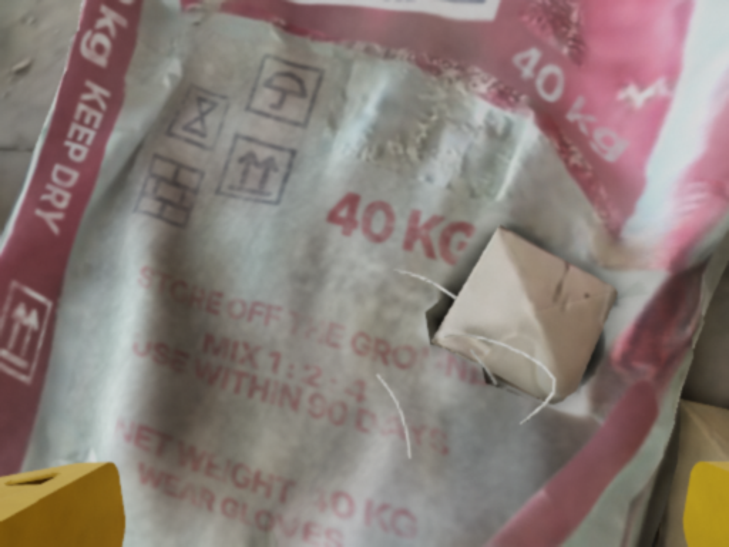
Out of the surface at 471,86 and the surface at 571,396, closest to the camera is the surface at 571,396.
The z-distance from the camera to the surface at 628,378 is 242 mm.
Of the surface at 516,64 and the surface at 430,526, the one with the larger depth is the surface at 516,64.
The estimated depth of the surface at 288,106 from the camera is 336 mm.
Looking through the camera, the surface at 241,252 is about 305 mm away.
The vector from the surface at 516,64 to the surface at 288,106 has a length of 139 mm.
The Euclidean distance from the surface at 471,86 to the surface at 628,378 measures 187 mm.
